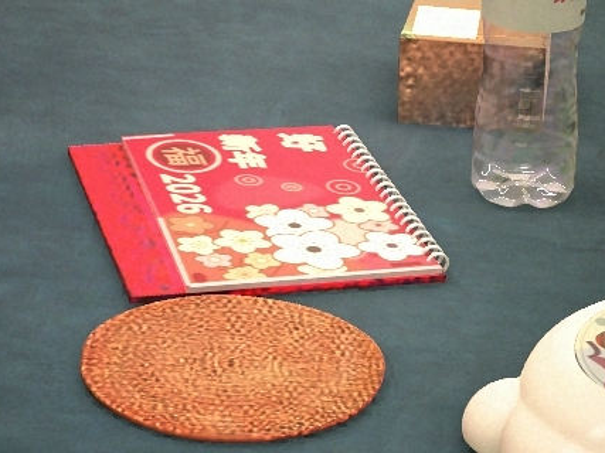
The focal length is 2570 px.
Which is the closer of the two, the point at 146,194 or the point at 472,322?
the point at 472,322

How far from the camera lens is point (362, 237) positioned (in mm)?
1452

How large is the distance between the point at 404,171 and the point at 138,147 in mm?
162

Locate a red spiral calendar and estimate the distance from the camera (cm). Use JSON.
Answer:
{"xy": [191, 198], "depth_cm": 149.1}

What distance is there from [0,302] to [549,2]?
35.8 centimetres

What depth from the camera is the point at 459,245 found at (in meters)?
1.469

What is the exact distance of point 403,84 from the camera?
1.625 m

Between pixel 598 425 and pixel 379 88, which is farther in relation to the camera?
pixel 379 88

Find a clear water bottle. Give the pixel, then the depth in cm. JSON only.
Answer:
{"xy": [541, 96], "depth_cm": 149.1}

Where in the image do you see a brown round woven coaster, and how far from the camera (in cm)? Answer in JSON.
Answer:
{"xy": [251, 375], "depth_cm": 130.2}

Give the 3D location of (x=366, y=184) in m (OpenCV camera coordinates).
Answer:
(0.038, -0.025, 1.521)

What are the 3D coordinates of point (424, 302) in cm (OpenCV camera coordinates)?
(6.6, 4.1, 140.0)

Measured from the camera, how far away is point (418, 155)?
158.9 centimetres

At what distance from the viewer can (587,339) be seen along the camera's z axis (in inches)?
49.44

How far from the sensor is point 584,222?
1506 mm

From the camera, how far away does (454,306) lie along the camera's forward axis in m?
1.396

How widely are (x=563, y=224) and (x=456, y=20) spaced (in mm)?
201

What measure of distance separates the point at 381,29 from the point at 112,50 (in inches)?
7.65

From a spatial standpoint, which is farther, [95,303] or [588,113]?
[588,113]

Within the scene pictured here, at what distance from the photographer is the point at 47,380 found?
1.299 metres
